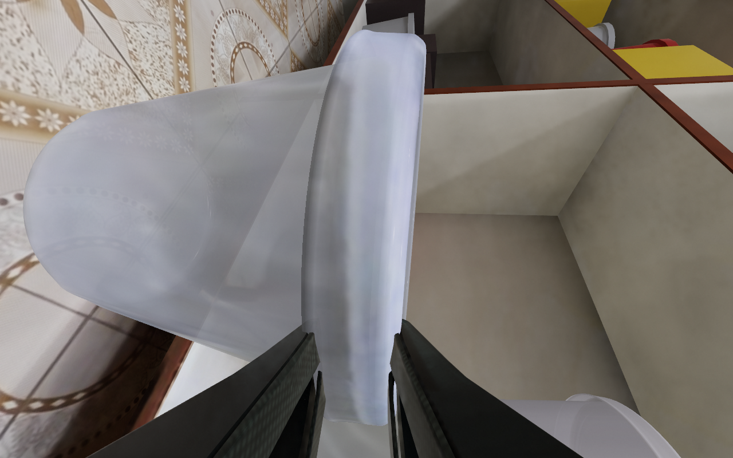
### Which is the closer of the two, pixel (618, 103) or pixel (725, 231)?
Should be pixel (725, 231).

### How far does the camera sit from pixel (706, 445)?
The depth is 36.4 cm.

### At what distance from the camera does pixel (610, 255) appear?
Roughly 55.0 cm from the viewpoint.

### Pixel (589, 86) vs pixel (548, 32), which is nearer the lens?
The closer one is pixel (589, 86).

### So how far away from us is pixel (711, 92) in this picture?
Around 48.8 cm.

